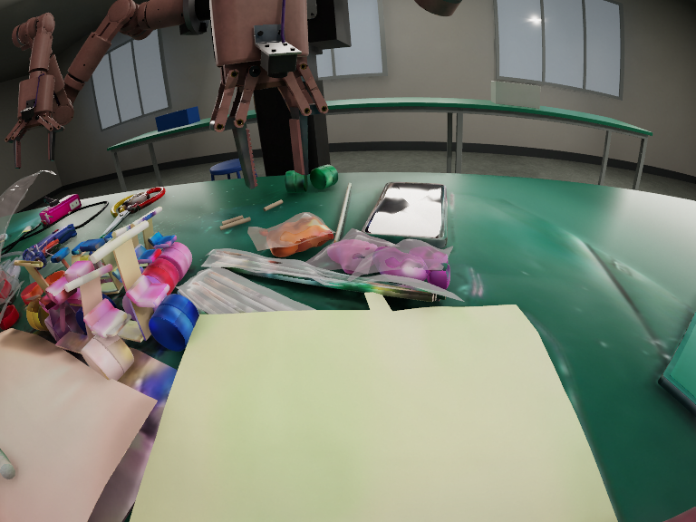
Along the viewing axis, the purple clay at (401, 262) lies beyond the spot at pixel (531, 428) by 10.1 centimeters.
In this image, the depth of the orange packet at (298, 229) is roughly 28.0 centimeters.
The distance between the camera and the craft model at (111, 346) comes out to 16.0 centimeters.
